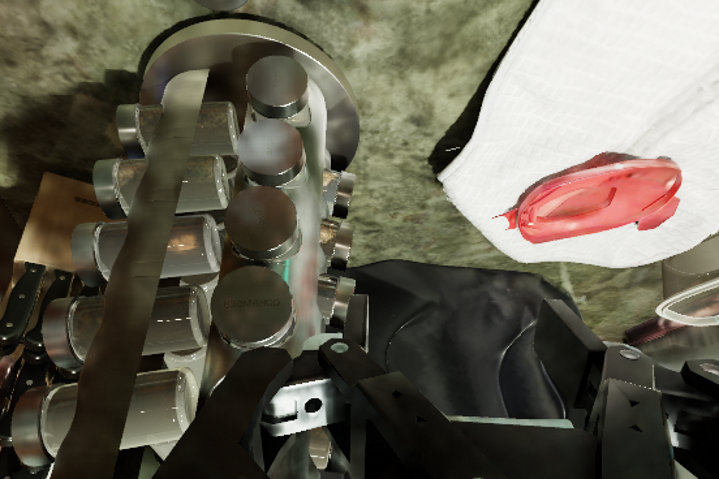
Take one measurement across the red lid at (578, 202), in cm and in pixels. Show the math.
Actual size ≈ 19.5 cm
Edges: (505, 212), (678, 190)
Apparent size = √((678 - 505)² + (212 - 190)²) = 174 px
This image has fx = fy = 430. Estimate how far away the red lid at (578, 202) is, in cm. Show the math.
Distance = focal length · actual size / apparent size = 430 · 19.5 / 174 = 48.2 cm
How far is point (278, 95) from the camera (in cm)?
30.0
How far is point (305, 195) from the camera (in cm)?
30.2
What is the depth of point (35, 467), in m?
0.360
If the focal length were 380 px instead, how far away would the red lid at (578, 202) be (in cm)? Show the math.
Distance = focal length · actual size / apparent size = 380 · 19.5 / 174 = 42.6 cm
